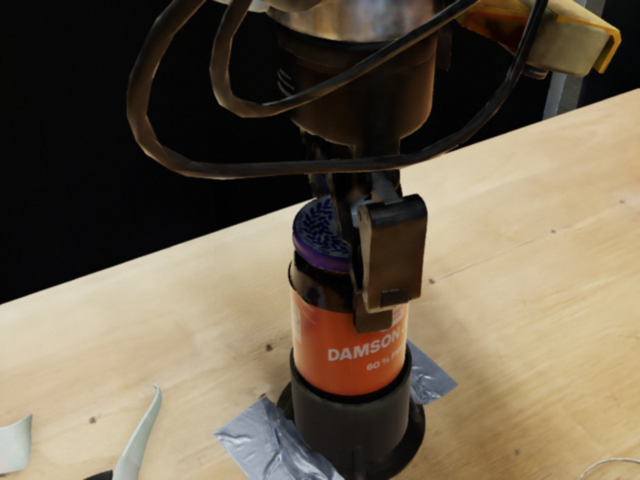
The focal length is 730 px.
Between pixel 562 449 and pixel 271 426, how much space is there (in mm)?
202

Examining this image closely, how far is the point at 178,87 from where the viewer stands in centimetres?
80.7

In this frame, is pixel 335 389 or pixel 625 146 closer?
pixel 335 389

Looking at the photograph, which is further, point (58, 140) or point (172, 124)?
point (172, 124)

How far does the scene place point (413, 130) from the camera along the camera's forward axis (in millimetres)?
342

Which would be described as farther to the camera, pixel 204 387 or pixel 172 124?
pixel 172 124

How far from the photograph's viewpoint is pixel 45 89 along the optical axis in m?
0.737

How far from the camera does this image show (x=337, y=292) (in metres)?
0.399

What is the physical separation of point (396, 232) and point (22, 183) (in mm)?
607

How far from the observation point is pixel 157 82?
31.25 inches

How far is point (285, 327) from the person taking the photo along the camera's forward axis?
58.3 centimetres

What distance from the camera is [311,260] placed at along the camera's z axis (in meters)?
0.396

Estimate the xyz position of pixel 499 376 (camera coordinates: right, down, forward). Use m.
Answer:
(0.135, 0.102, 0.546)

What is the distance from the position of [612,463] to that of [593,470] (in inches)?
0.57

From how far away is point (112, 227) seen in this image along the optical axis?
881 mm

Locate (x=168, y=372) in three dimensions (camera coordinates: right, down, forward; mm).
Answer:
(-114, 100, 551)

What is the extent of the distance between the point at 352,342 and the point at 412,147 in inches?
27.91
